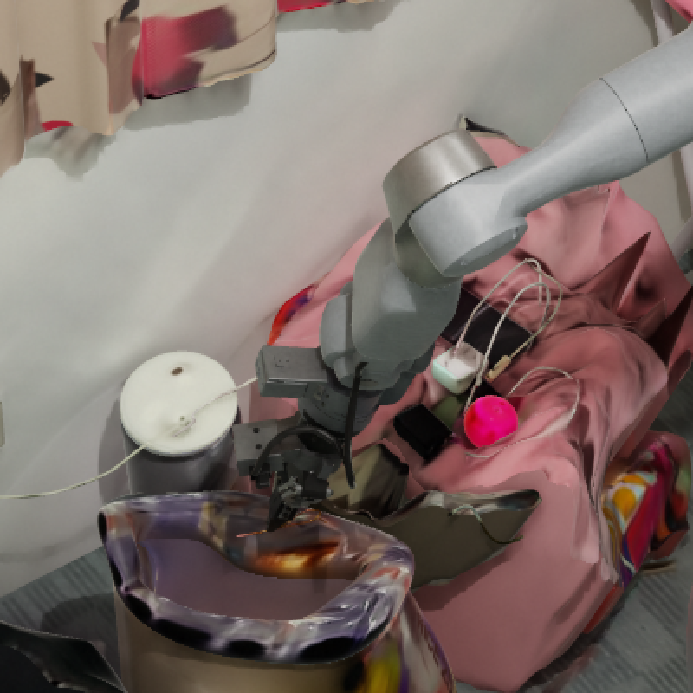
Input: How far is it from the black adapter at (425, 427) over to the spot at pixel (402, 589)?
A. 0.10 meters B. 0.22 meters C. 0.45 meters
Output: B.
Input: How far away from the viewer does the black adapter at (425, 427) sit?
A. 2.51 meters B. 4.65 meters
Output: B.
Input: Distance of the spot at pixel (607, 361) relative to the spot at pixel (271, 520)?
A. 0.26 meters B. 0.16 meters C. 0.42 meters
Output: C.
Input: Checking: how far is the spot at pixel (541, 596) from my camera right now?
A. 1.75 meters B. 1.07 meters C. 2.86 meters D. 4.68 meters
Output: D.
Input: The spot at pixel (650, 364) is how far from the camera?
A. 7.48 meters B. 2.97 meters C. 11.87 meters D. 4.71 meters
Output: D.
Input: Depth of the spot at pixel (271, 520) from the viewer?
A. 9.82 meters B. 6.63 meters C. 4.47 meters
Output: C.
